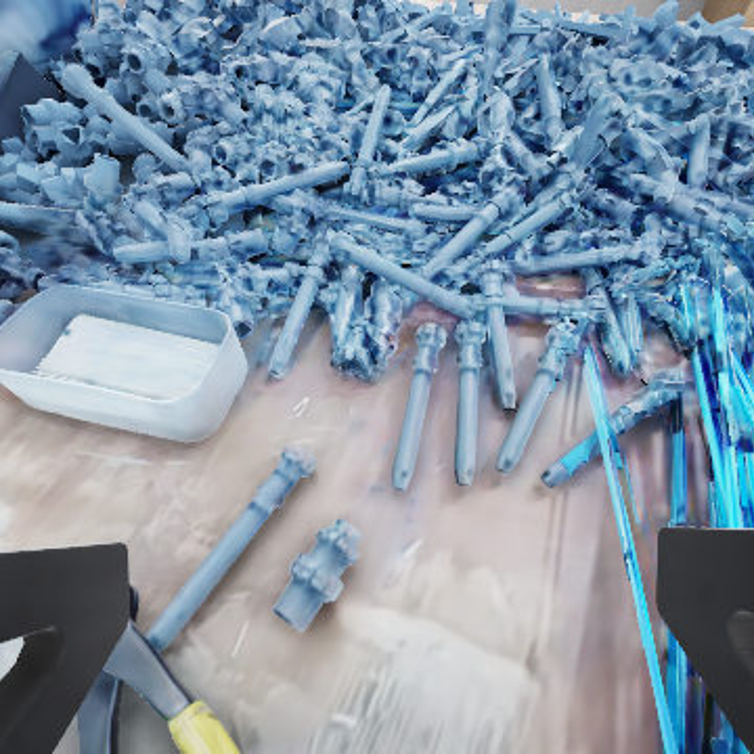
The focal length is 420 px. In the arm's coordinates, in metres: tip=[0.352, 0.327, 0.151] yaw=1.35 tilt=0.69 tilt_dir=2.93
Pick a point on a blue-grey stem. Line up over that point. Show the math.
Blue-grey stem: at (426, 342)
Spot straight below the gripper: (389, 644)
Error right in the picture ≈ 0.021 m
Error up in the picture ≈ 0.146 m
Picture right, in the arm's axes = (cos(yaw), sin(yaw)) = (cos(1.35), sin(1.35)) = (0.219, 0.976)
Picture up, in the arm's axes = (-sin(yaw), cos(yaw)) = (-0.976, 0.219)
Move = error right × picture right + error up × picture up = 0.021 × (0.219, 0.976) + 0.146 × (-0.976, 0.219) = (-0.138, 0.052) m
Goal = tip + move = (0.352, 0.327) + (-0.138, 0.052) = (0.214, 0.379) m
Length of the move = √((-0.138)² + 0.052²) = 0.147 m
Lined up before the move (within 0.02 m)? 0.147 ≥ 0.02, so no
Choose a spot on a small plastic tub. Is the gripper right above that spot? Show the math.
Small plastic tub: at (38, 325)
Spot straight below the gripper: (389, 644)
Error right in the picture ≈ -0.197 m
Error up in the picture ≈ 0.150 m
Picture right, in the arm's axes = (cos(yaw), sin(yaw)) = (cos(1.35), sin(1.35)) = (0.219, 0.976)
Picture up, in the arm's axes = (-sin(yaw), cos(yaw)) = (-0.976, 0.219)
Move = error right × picture right + error up × picture up = -0.197 × (0.219, 0.976) + 0.150 × (-0.976, 0.219) = (-0.190, -0.159) m
Goal = tip + move = (0.352, 0.327) + (-0.190, -0.159) = (0.162, 0.168) m
Length of the move = √((-0.190)² + (-0.159)²) = 0.248 m
Lined up (within 0.02 m)? 0.248 ≥ 0.02, so no
